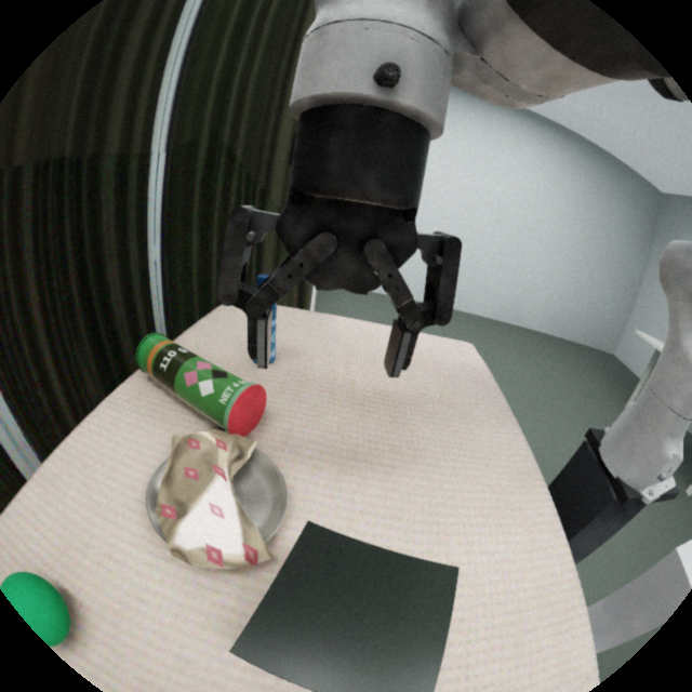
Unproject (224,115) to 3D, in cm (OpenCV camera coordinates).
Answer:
(-27.5, -52.2, 47.3)

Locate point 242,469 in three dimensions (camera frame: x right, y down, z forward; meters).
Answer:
(-0.110, 0.132, 0.279)

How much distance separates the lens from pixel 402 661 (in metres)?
0.09

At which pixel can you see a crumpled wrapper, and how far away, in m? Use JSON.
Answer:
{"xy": [189, 501], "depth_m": 0.195}

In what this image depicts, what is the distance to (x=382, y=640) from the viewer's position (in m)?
0.10

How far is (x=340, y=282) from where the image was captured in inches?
6.54

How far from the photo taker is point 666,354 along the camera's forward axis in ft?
0.79

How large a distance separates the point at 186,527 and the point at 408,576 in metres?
0.17

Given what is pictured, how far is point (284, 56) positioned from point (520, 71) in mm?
699

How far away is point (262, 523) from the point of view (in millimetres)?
227

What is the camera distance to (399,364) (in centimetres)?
19.8

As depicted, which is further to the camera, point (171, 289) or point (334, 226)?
point (171, 289)

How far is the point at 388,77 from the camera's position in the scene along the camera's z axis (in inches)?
3.21

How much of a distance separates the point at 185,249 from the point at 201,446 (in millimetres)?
526

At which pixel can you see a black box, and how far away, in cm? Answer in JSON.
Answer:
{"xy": [324, 603], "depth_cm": 11.7}

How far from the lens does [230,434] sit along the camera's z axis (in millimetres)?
294

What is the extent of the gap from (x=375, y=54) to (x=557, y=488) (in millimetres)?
661

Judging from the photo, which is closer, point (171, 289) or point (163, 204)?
point (163, 204)

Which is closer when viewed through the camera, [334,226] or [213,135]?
[334,226]
